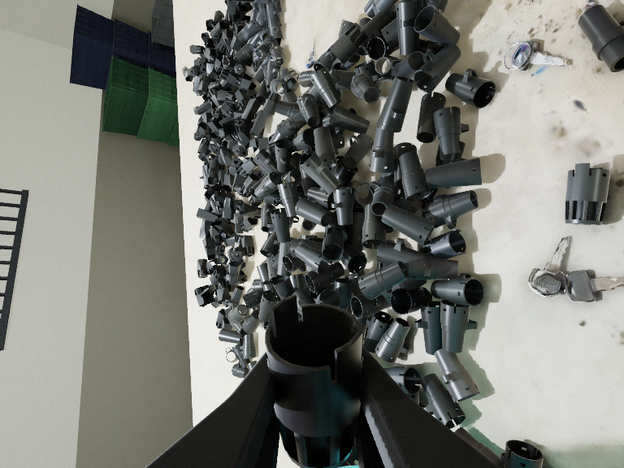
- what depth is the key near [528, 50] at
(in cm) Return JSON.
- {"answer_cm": 31.2}
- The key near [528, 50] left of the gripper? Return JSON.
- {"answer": false}
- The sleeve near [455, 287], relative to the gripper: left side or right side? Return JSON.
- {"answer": "right"}
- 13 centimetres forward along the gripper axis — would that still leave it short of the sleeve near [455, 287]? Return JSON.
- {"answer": true}
